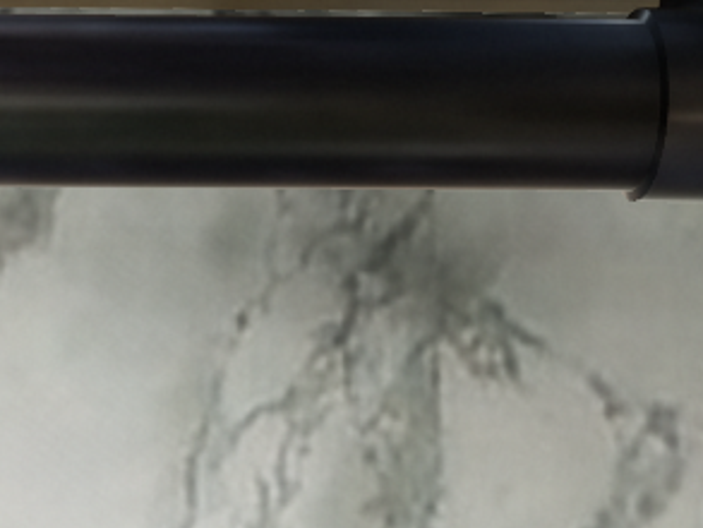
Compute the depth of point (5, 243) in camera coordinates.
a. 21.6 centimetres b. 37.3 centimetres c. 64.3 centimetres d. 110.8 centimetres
a
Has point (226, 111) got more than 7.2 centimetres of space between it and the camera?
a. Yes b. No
a
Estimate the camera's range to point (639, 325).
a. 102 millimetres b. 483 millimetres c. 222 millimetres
c
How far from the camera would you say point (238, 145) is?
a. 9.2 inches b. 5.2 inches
b
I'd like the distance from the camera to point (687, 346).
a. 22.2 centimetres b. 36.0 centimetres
a
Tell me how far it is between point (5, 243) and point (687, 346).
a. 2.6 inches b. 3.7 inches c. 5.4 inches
c
